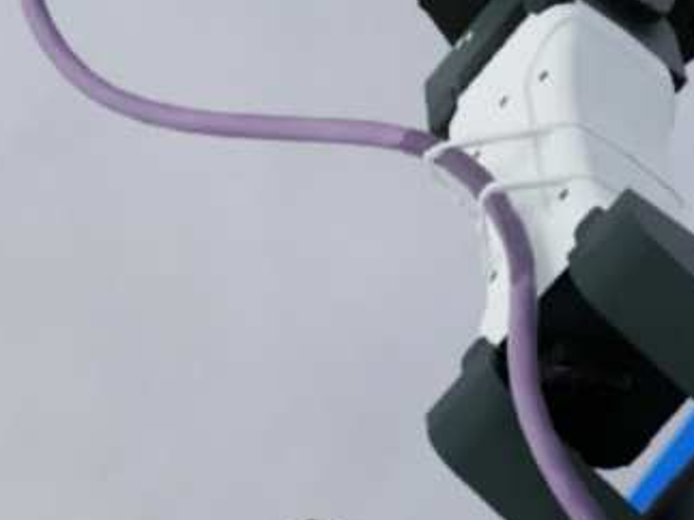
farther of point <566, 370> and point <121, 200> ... Point <121, 200>.
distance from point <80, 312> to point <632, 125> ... 0.940 meters.
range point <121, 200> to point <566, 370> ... 1.025 meters.
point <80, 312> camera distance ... 1.976 meters.
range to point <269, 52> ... 1.909 meters.
